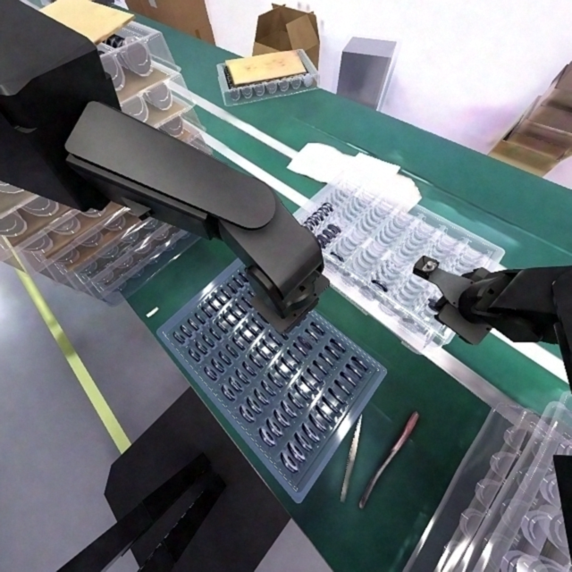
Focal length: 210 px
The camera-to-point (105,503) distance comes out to 95 centimeters.
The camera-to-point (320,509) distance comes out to 35 centimeters.
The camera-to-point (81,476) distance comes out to 99 centimeters.
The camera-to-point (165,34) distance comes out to 123 centimeters.
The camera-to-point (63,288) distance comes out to 142 centimeters.
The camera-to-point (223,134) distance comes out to 80 centimeters.
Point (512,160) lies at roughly 123 centimeters from the camera.
